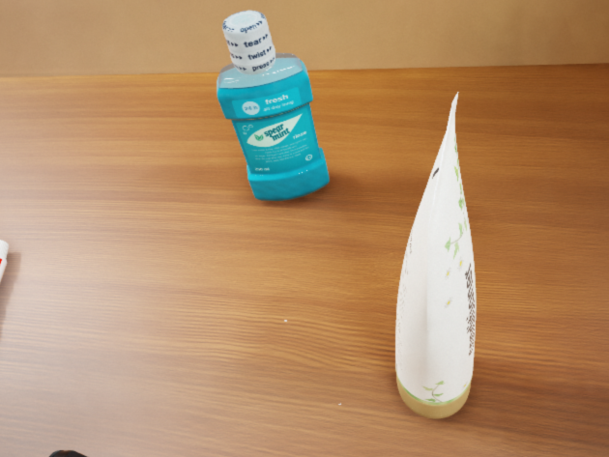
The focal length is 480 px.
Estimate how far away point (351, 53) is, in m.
0.588
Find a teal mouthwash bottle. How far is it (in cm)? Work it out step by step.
Pixel: (280, 136)
Edge pixels: (237, 137), (313, 118)
Span in the image = sqrt((313 - 237)^2 + (137 - 118)^2) = 78 px
True span: about 6.6 cm
Depth = focal length * true span / span in the image = 480 * 6.6 / 78 = 40.6 cm
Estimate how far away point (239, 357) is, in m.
0.352
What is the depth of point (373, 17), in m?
0.551
